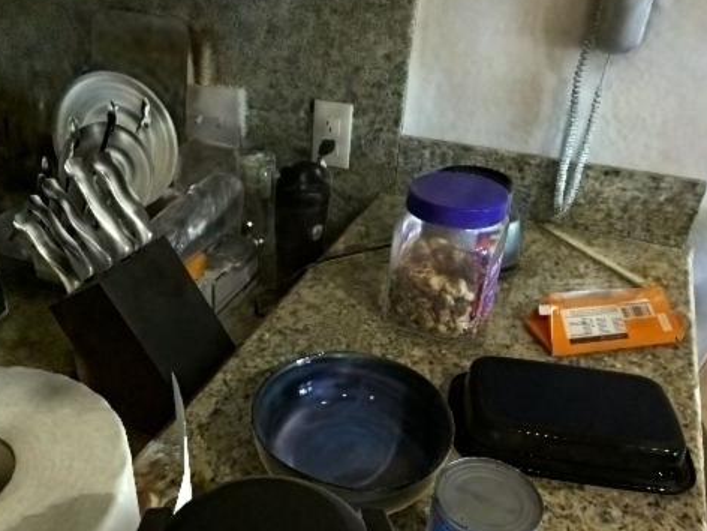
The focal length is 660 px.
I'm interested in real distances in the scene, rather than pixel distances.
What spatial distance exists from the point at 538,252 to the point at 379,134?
0.336 metres

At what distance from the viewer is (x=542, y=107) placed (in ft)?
3.586

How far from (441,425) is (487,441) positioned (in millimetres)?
60

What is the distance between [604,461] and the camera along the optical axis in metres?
0.643

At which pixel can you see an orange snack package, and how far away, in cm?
[605, 326], 84.7 cm

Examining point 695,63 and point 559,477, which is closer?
point 559,477

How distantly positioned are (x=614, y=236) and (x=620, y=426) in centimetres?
52.9

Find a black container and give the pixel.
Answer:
(580, 438)

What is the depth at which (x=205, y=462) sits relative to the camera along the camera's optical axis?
2.032ft

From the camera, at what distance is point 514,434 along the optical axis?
0.644 metres

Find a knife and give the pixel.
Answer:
[63,203]

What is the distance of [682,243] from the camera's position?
1.093 metres

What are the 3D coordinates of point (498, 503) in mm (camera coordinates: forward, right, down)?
(472, 100, 167)

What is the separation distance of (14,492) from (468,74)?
1005mm

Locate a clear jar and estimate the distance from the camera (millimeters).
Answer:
(451, 296), 791 millimeters

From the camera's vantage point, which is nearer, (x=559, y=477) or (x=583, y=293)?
(x=559, y=477)

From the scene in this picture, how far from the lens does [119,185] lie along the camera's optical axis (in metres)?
0.781

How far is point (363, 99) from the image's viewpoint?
1163 millimetres

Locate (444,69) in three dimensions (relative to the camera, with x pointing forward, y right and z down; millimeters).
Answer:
(1117, 139, -309)

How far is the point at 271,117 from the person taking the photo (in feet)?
4.052

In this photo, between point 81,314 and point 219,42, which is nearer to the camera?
point 81,314
